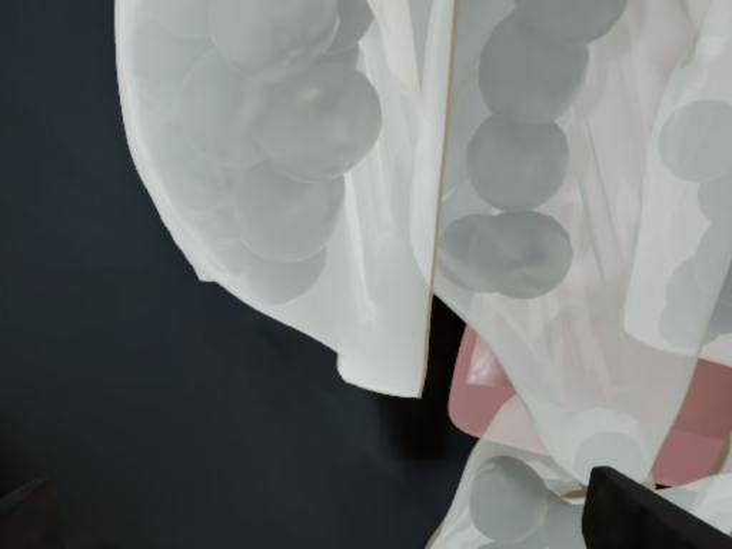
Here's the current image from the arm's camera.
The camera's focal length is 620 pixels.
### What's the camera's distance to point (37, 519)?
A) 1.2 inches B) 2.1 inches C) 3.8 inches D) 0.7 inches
C)

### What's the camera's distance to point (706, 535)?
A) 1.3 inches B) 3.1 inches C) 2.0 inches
B)

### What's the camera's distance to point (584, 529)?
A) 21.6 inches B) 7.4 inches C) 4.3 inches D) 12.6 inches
C)

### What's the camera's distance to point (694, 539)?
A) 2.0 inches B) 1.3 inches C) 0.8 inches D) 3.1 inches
D)

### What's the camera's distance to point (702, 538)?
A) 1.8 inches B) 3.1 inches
B)

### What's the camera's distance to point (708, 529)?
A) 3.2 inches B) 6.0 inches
A)

